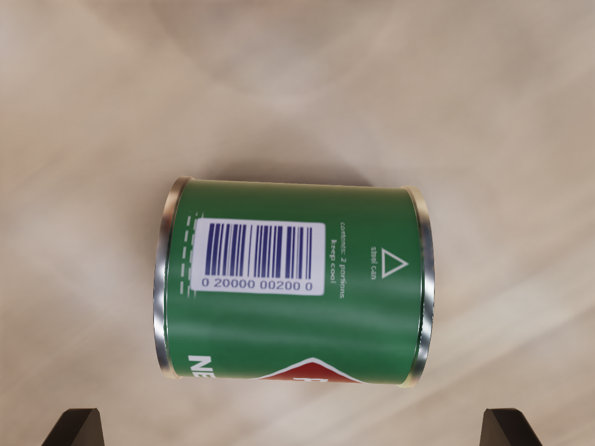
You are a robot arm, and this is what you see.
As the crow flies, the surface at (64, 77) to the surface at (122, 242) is 2.5 inches.
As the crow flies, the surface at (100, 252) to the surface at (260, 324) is 3.7 inches.
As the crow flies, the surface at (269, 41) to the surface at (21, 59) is 3.4 inches.
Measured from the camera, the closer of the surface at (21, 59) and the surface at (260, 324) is the surface at (260, 324).
